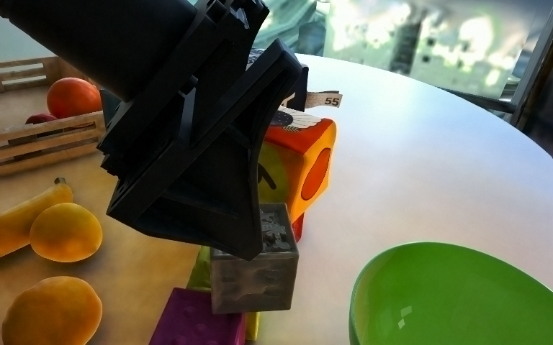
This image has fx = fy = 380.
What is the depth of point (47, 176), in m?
0.466
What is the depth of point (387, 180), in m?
0.517
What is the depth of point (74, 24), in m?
0.145
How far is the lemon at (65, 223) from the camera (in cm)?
34.2
